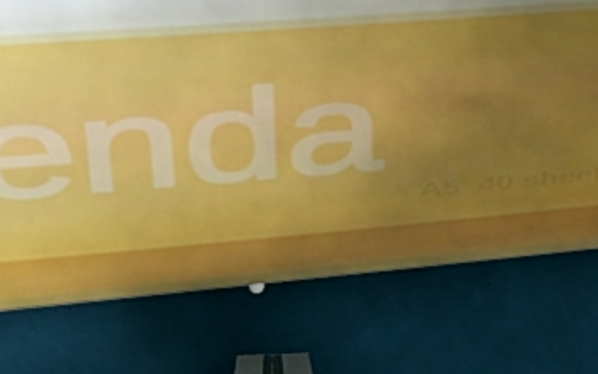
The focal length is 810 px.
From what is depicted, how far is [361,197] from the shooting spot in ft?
0.510

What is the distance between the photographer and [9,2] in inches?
5.38

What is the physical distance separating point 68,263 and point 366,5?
7.2 centimetres

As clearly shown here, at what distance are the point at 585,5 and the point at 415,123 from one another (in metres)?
0.039

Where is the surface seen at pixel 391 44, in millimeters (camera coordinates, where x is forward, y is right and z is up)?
(150, 17, 26)

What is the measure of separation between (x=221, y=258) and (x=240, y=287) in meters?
0.011

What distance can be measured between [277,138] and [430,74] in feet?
0.101

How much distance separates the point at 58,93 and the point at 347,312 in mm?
72

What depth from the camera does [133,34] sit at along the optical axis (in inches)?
5.55

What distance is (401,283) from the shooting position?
169 millimetres

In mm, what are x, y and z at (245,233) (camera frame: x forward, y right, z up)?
(153, -10, -9)

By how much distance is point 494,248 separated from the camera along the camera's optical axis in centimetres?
16.6

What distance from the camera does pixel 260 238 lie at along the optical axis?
0.154 metres

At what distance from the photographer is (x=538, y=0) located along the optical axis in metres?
0.156

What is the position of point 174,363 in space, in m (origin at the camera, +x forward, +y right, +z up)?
(0.160, -0.025, -0.035)

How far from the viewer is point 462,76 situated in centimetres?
15.4

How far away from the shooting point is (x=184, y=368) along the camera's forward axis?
16.1 centimetres
